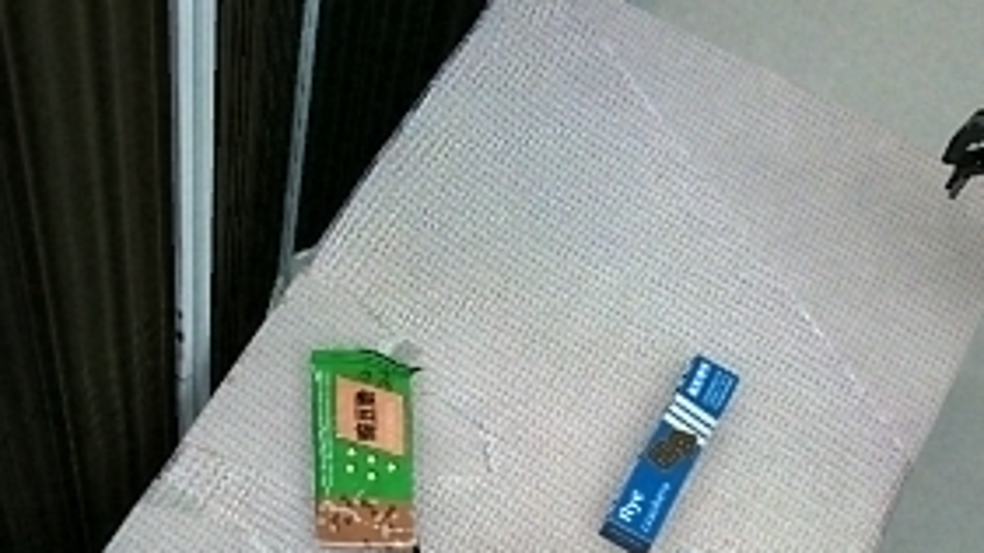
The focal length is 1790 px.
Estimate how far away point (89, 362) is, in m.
1.61
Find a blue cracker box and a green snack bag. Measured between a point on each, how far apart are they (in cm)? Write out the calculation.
Blue cracker box: pixel (688, 418), depth ≈ 176.0 cm
Green snack bag: pixel (376, 456), depth ≈ 175.3 cm
Offset across the image ≈ 30.9 cm
Depth offset = 176.0 - 175.3 = 0.7 cm
Total distance = sqrt(offset across the image^2 + depth offset^2) = sqrt(30.9^2 + 0.7^2) = 30.9 cm
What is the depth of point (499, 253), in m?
1.88
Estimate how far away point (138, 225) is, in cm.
147.8
